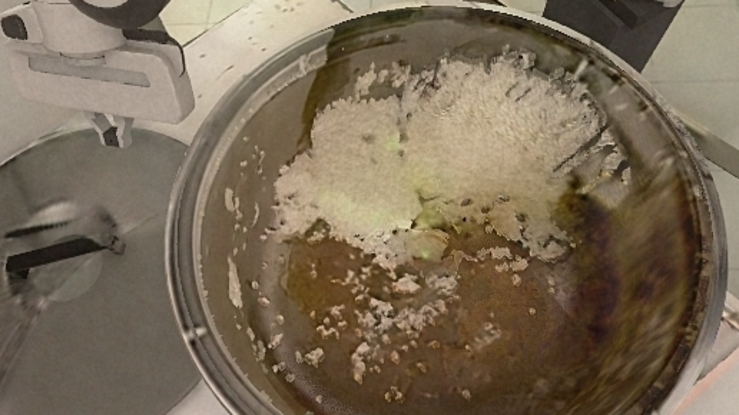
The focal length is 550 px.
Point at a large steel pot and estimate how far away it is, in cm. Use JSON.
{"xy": [483, 212], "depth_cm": 68.9}
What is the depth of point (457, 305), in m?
0.648
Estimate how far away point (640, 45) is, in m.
0.903
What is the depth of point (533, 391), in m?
0.600
